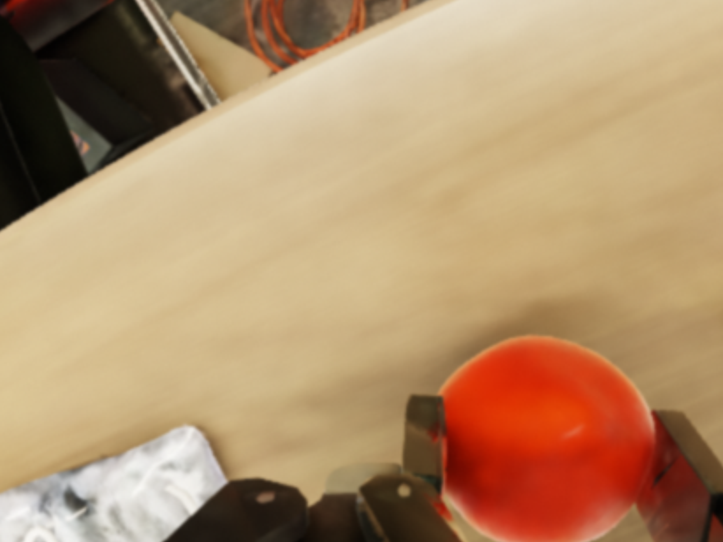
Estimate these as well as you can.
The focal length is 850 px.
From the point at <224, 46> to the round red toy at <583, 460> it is 118 centimeters.
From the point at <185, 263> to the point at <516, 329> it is 9 centimeters.
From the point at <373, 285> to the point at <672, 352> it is 8 centimeters.
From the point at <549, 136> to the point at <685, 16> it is 5 centimeters.
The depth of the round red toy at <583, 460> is 14 centimeters.
